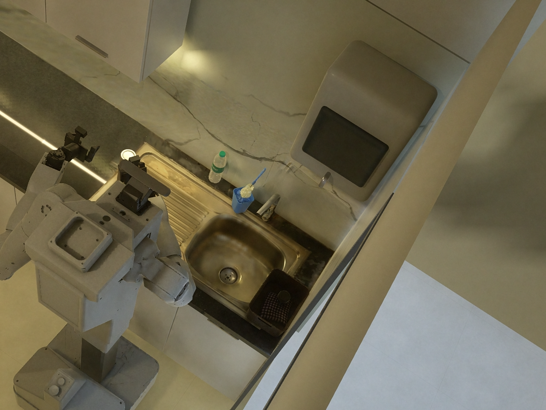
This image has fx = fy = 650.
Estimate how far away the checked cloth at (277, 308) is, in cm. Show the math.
Physical size ~ 11.9 cm
Edges: (262, 303), (288, 312)
Size in the image = sqrt((288 - 262)**2 + (312 - 303)**2) = 28 px
Distance from the camera = focal length * physical size / size in the image = 650 * 11.9 / 28 = 276.2 cm
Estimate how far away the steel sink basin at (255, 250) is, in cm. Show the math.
Physical size ~ 33.4 cm
Edges: (212, 286), (257, 229)
Size in the image = sqrt((257 - 212)**2 + (286 - 229)**2) = 73 px
Distance from the camera = focal length * physical size / size in the image = 650 * 33.4 / 73 = 297.4 cm
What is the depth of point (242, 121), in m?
2.741
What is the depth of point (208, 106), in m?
2.784
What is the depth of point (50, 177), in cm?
244.6
